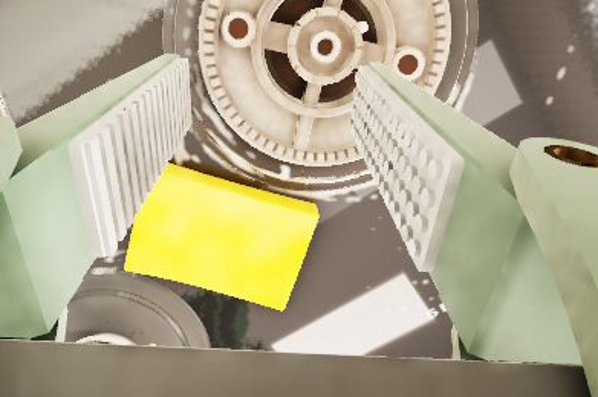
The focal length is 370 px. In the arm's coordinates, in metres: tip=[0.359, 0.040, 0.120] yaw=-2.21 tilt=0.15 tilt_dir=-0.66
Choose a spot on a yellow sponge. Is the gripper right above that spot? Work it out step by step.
Yellow sponge: at (222, 226)
Going straight down, the gripper lands at: (272, 72)
Offset right in the image: about -0.029 m
Offset up in the image: about -0.101 m
Image right, in the arm's axes = (cos(yaw), sin(yaw)) = (cos(-2.21), sin(-2.21)) = (-0.597, -0.803)
Image up, in the arm's axes = (-sin(yaw), cos(yaw)) = (0.803, -0.597)
Move = offset right * image right + offset up * image up = -0.029 * (-0.597, -0.803) + (-0.101) * (0.803, -0.597) = (-0.064, 0.084) m
Goal = tip + move = (0.359, 0.040) + (-0.064, 0.084) = (0.295, 0.124) m
Distance to move = sqrt((-0.064)^2 + 0.084^2) = 0.106 m
Lined up (within 0.02 m)? 0.106 >= 0.02, so no
